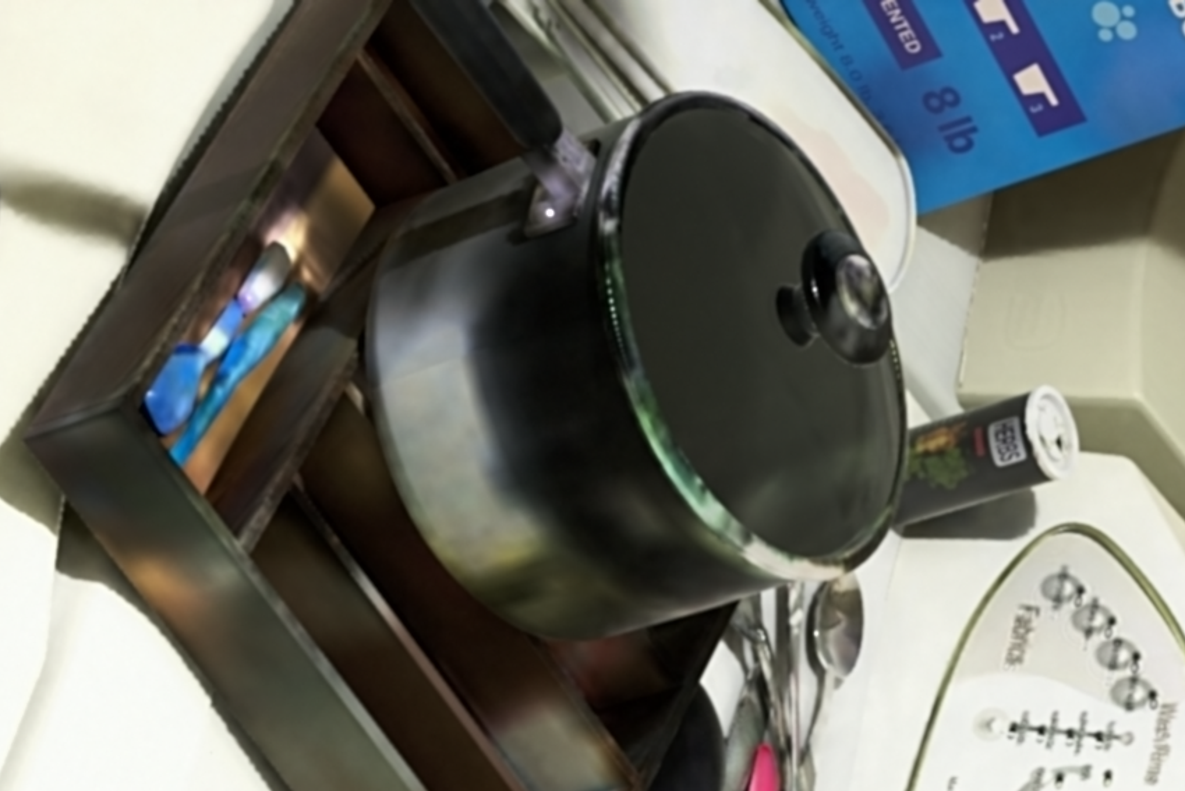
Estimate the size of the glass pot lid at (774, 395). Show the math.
Actual span: about 19.0 cm
Edge pixels: (674, 93), (835, 577)
Span in the image = sqrt((835 - 674)^2 + (577 - 93)^2) = 510 px
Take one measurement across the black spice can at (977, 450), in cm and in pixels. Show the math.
Actual span: about 4.0 cm
Edge pixels: (966, 410), (991, 499)
Span in the image = sqrt((991 - 966)^2 + (499 - 410)^2) = 92 px
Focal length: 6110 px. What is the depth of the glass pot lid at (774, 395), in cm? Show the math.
Depth = focal length * actual span / span in the image = 6110 * 19.0 / 510 = 227.6 cm
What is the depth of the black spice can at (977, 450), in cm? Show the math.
Depth = focal length * actual span / span in the image = 6110 * 4.0 / 92 = 265.7 cm
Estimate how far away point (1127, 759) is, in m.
2.627
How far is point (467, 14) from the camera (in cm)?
217.2
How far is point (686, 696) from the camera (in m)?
2.420
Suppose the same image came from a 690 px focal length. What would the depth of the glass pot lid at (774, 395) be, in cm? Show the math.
Depth = focal length * actual span / span in the image = 690 * 19.0 / 510 = 25.7 cm
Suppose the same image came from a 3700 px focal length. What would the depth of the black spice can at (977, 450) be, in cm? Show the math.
Depth = focal length * actual span / span in the image = 3700 * 4.0 / 92 = 160.9 cm
